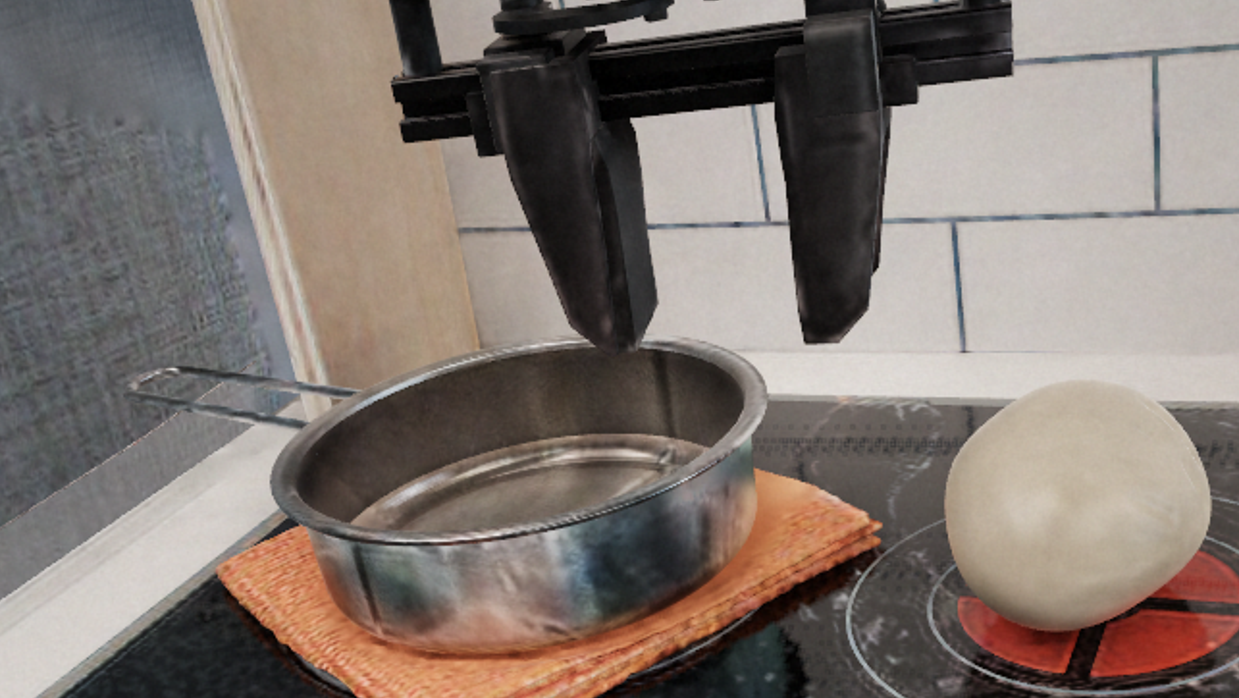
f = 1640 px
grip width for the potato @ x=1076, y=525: 0.05 m
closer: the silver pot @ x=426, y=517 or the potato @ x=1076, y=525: the potato
